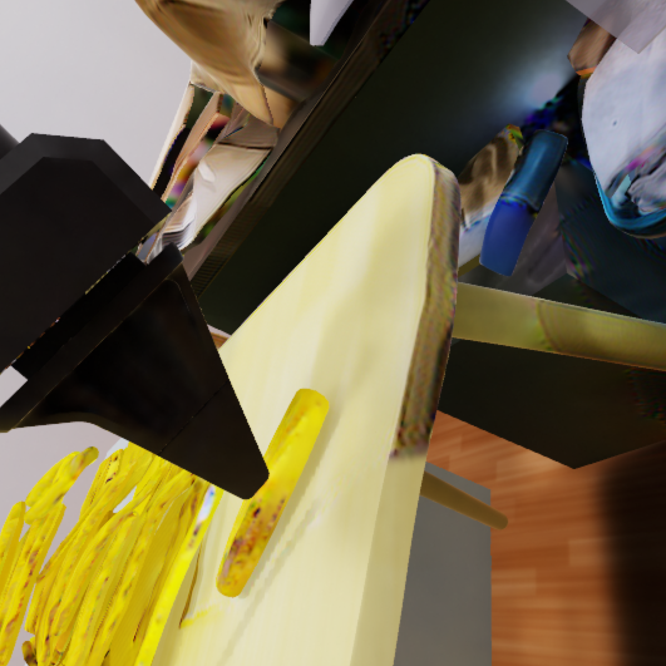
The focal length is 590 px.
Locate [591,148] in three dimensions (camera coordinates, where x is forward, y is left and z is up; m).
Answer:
(0.380, -0.161, 0.114)

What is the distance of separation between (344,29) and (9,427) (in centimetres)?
31.9

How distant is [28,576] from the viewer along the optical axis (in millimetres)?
324

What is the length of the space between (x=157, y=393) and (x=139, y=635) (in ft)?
0.70

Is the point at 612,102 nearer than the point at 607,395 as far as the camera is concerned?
Yes

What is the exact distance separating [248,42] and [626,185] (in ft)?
0.87

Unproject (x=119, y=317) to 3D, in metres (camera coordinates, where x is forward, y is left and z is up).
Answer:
(0.131, 0.048, 0.003)

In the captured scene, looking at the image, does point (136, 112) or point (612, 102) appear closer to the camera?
point (612, 102)

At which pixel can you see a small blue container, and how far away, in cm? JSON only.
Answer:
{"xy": [498, 235], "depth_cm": 44.3}

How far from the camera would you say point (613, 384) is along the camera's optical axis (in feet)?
1.80

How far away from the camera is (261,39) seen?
31.7 centimetres

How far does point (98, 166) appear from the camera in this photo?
11.1cm

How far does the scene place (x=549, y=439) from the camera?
2.133 feet

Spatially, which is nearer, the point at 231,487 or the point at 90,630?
the point at 231,487

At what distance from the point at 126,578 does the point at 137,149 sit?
1540 millimetres

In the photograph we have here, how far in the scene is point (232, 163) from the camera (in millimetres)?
444

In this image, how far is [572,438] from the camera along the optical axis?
2.106 feet

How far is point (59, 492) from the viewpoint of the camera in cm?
36.0
